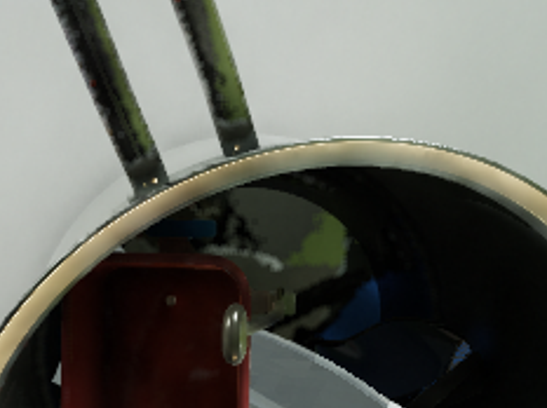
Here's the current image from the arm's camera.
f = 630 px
does the camera sit more than 200 mm from the spot at column 73, row 5

no

The spot at column 64, row 116 vs the spot at column 294, row 155, which is nearer the lens?

the spot at column 294, row 155

Tell me the distance between the camera and the spot at column 444, row 317. Use mm.

about 242 mm

Can you tell how far the spot at column 487, row 170 is from the camera (mm)?

about 133 mm

